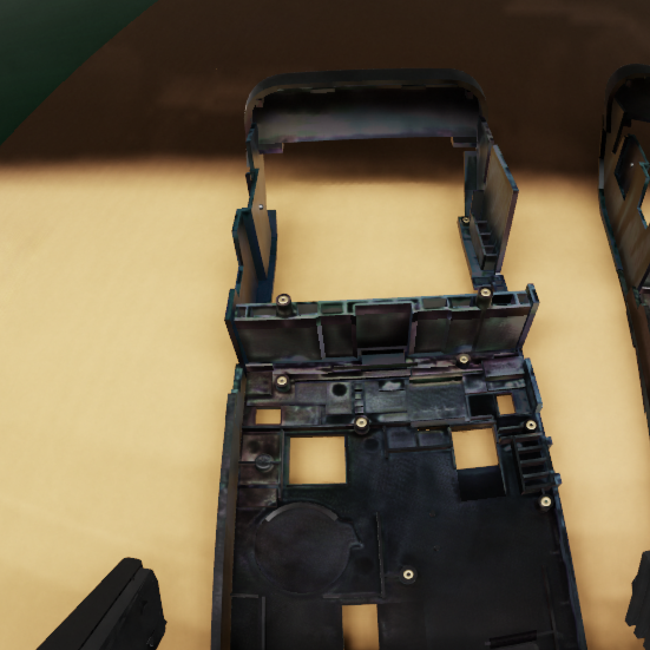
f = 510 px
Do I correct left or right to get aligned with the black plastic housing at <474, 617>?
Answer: Right, I think.
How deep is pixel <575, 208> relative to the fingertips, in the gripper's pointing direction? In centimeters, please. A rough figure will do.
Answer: 11 cm from the fingertips.
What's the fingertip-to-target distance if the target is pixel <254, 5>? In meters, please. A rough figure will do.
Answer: roughly 0.36 m
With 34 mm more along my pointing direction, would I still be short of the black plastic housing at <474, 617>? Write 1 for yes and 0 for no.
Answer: 0
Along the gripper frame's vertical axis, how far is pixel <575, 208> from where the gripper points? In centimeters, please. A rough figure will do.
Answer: Move the gripper 8 cm up.
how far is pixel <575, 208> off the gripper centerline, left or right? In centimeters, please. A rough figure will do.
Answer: Looks like 7 cm to the right.
